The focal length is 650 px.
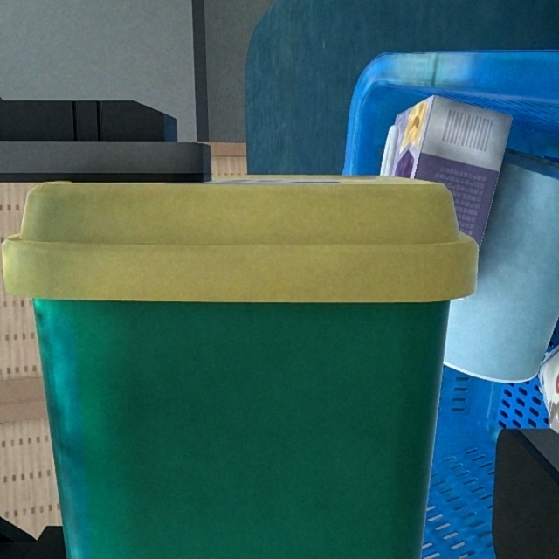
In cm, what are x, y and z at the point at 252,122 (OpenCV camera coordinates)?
(-3.6, -21.0, 87.6)

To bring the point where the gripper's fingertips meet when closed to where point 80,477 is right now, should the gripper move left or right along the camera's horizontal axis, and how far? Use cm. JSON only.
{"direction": "left", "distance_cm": 2.5}

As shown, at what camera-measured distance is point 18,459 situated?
3.834ft

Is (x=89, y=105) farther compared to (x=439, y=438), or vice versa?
(x=439, y=438)

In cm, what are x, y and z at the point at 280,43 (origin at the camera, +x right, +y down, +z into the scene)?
(0.2, -27.5, 76.1)

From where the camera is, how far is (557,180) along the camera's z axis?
296 mm

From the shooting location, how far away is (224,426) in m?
0.10

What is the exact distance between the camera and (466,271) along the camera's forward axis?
9.2cm

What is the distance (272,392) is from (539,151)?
0.32 m

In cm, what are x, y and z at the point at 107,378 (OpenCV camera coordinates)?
(-2.5, 1.5, 9.7)

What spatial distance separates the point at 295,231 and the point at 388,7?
49.2cm

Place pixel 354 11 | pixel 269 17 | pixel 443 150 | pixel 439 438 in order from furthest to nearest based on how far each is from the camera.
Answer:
pixel 269 17
pixel 354 11
pixel 439 438
pixel 443 150

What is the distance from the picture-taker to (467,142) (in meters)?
0.29

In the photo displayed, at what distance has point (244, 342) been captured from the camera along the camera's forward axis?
0.309ft

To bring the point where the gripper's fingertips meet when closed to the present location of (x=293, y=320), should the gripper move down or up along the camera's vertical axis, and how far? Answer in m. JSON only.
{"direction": "up", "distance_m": 0.026}

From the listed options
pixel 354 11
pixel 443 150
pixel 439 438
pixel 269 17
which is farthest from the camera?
pixel 269 17

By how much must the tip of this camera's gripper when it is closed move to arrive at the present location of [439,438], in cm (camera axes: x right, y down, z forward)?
(11.0, 7.2, 32.1)

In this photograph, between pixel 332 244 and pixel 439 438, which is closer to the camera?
pixel 332 244

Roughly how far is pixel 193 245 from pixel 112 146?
30 mm

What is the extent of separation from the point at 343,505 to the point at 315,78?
620 millimetres

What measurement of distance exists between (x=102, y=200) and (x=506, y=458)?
69 mm

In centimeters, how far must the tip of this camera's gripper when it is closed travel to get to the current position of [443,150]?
22.3

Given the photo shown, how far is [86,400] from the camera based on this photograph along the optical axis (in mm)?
98

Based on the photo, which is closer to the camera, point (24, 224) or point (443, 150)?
point (24, 224)

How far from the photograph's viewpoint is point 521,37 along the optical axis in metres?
0.38

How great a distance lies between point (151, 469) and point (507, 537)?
2.11 inches

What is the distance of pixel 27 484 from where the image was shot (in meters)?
1.17
